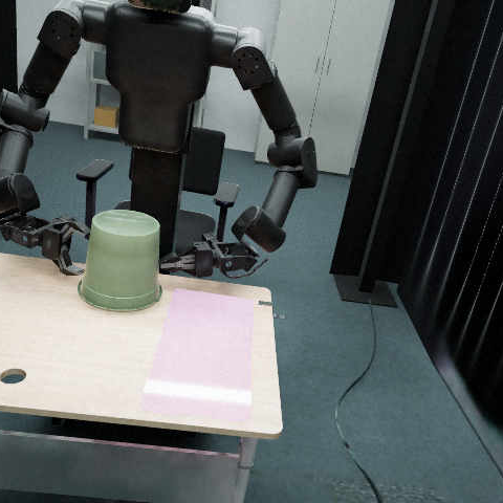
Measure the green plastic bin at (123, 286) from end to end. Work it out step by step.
Physical size ≈ 27.0 cm
Endpoints: (119, 209), (119, 312)
Size in the image = 312 - 209 = 103 px
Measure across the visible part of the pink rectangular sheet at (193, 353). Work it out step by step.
Physical size ≈ 21.8 cm
Endpoints: (157, 349), (251, 360)
Size in the image = √((251 - 157)² + (360 - 349)²) = 95 px
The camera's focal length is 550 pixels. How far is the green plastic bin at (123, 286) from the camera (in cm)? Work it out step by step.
Depth = focal length × physical size / size in the image = 550 × 27.0 / 103 = 144.2 cm
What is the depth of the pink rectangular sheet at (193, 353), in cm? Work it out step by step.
Depth = focal length × physical size / size in the image = 550 × 21.8 / 95 = 126.2 cm
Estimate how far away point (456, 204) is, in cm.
251.5
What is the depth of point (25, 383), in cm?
109.1
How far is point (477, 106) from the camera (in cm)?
251.9
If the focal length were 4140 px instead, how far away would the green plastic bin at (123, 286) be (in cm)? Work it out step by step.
Depth = focal length × physical size / size in the image = 4140 × 27.0 / 103 = 1085.2 cm
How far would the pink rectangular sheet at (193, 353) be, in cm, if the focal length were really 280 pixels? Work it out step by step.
Depth = focal length × physical size / size in the image = 280 × 21.8 / 95 = 64.3 cm
